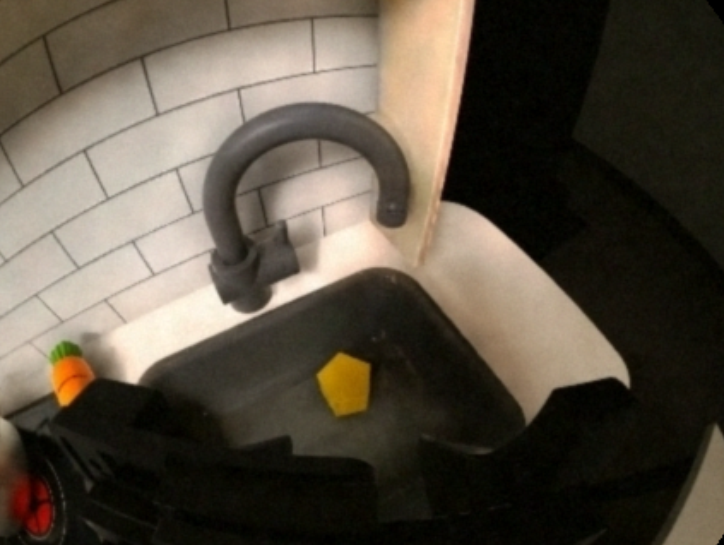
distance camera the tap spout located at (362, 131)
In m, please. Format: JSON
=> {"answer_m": 0.144}
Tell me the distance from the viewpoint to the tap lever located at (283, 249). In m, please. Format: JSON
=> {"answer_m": 0.211}
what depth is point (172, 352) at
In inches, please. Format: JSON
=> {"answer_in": 7.8}
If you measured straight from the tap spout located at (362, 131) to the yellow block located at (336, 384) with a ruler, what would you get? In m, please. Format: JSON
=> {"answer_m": 0.164}
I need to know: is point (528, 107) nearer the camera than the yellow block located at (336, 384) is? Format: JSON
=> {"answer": false}
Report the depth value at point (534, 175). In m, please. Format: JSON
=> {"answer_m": 1.329}
